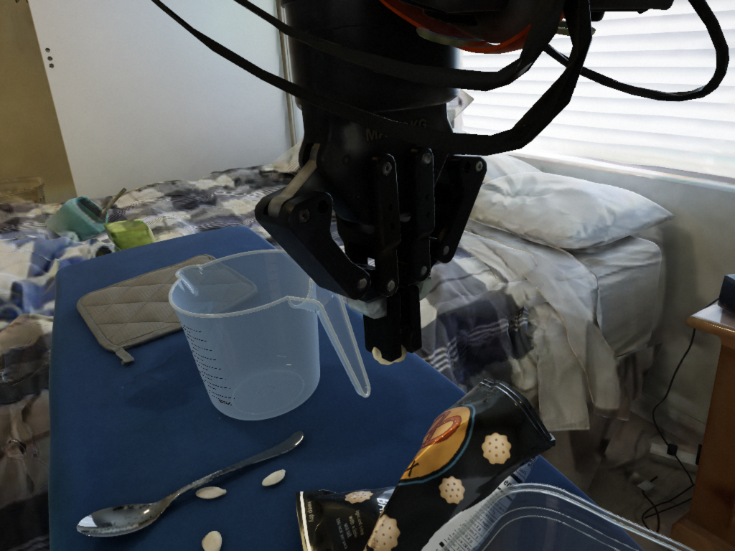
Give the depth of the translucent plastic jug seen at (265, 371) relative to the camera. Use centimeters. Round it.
Estimated at 48cm.
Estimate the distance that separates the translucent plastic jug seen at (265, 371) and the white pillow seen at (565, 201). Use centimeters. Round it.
About 118cm apart.
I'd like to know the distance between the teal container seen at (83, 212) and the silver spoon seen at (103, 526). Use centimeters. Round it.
Around 145cm.
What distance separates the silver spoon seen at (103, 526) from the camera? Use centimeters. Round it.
The camera is 41cm from the silver spoon seen at (103, 526).
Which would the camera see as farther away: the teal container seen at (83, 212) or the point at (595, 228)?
Looks like the teal container seen at (83, 212).
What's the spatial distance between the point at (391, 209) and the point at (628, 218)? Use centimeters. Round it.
It's about 140cm.
